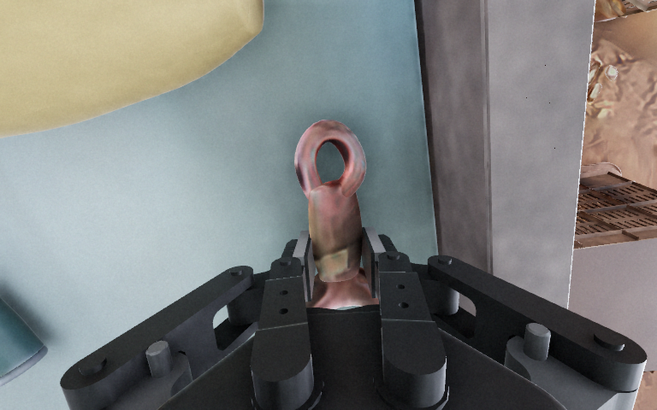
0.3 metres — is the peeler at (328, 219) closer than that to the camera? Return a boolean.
true

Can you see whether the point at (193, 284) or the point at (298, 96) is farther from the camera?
the point at (193, 284)

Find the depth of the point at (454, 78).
about 0.117 metres

